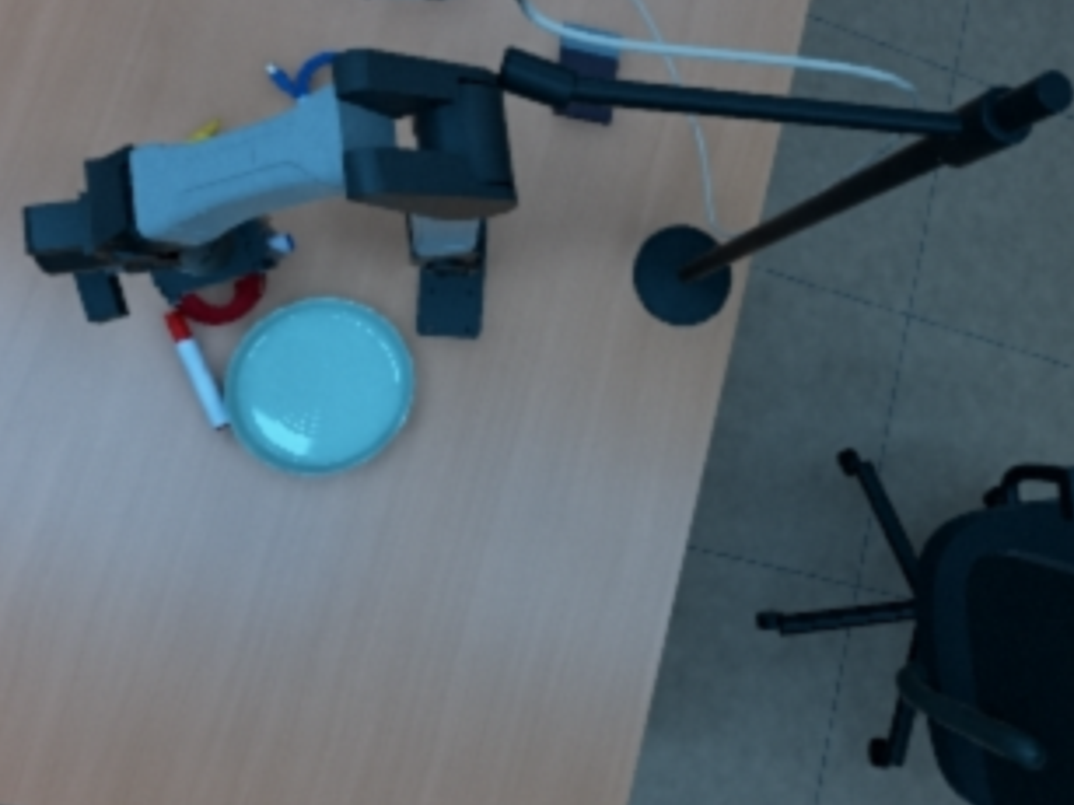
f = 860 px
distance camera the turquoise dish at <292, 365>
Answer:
about 89.5 centimetres
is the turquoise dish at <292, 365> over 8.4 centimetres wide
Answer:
yes
